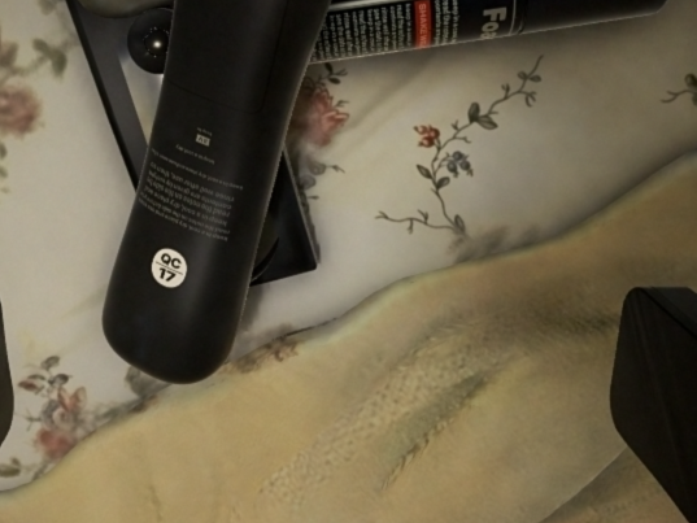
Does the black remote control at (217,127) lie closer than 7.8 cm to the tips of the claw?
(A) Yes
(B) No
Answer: (B)
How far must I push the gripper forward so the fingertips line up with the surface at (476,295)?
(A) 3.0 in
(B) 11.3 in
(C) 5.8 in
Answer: (C)
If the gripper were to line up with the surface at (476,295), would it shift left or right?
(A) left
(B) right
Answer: (B)
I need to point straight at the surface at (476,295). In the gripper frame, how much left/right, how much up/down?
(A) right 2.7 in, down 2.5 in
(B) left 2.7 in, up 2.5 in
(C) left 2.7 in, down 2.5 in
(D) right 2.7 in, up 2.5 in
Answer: (A)
